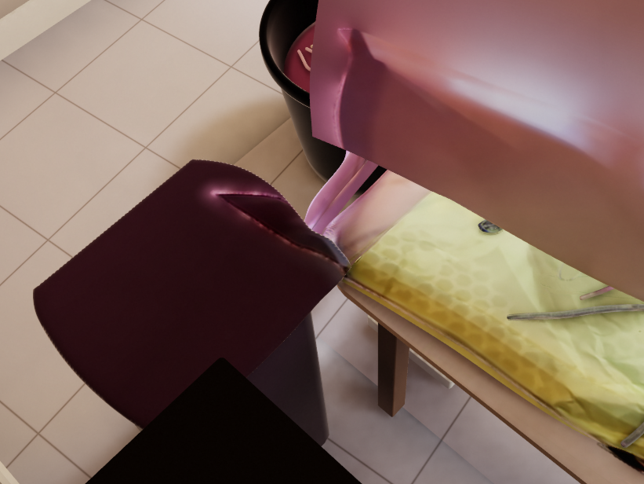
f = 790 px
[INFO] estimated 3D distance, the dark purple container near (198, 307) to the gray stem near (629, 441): 20 inches
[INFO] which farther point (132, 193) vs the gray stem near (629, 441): Point (132, 193)
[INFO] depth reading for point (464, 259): 39 inches
